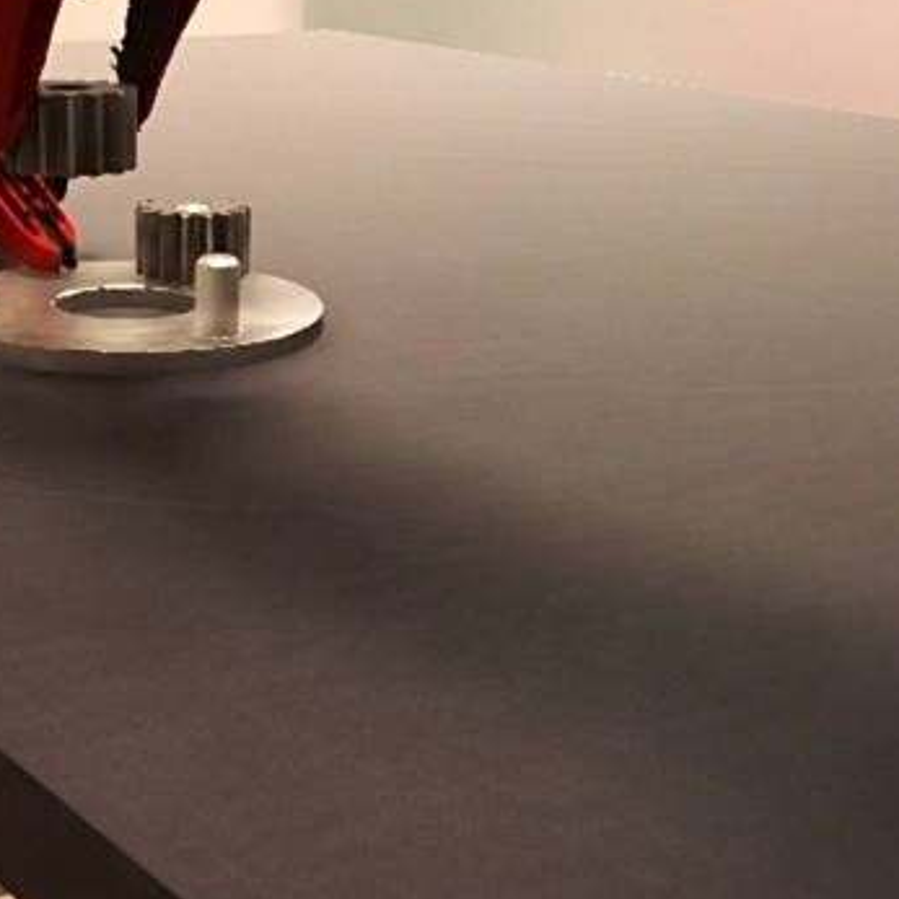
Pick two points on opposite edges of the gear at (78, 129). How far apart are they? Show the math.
True size ≈ 3.6 cm
Edges: (21, 129), (136, 129)
Size in the image = 136 − 21 = 115 px
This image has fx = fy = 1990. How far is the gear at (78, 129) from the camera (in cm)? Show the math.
Depth = focal length × true size / size in the image = 1990 × 3.6 / 115 = 62.3 cm
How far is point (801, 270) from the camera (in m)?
0.81
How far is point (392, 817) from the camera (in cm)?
35.1
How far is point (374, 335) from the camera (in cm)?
68.9
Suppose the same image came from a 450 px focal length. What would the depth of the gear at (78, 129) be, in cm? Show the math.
Depth = focal length × true size / size in the image = 450 × 3.6 / 115 = 14.1 cm
